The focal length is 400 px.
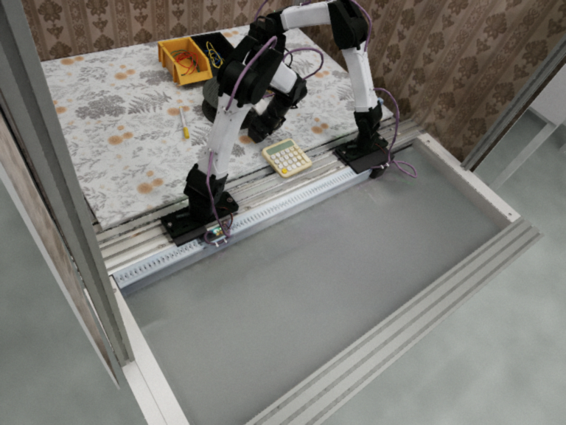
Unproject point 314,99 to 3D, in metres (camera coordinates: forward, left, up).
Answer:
(1.474, -0.116, 0.417)

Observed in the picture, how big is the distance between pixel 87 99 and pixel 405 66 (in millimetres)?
1099

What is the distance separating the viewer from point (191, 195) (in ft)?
3.232

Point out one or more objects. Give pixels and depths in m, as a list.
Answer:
- yellow calculator [278, 156]: 1.232 m

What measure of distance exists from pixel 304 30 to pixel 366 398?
5.351 ft

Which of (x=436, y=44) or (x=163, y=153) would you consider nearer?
(x=163, y=153)

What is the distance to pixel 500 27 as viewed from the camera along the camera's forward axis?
116.9 centimetres

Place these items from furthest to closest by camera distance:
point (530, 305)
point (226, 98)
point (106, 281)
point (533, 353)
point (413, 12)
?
point (530, 305) > point (533, 353) > point (413, 12) > point (226, 98) > point (106, 281)

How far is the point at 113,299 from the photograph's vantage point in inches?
23.09

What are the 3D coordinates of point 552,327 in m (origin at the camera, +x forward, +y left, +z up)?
(2.006, -1.360, -0.578)

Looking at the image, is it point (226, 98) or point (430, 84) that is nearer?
point (226, 98)

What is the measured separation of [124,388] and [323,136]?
1.168 meters

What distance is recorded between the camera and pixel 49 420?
1365mm

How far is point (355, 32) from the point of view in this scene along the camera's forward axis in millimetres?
1089

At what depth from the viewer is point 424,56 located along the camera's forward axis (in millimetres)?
1384

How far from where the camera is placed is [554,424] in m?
1.709

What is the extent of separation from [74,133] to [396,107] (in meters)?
0.941

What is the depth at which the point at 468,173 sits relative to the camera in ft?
4.594
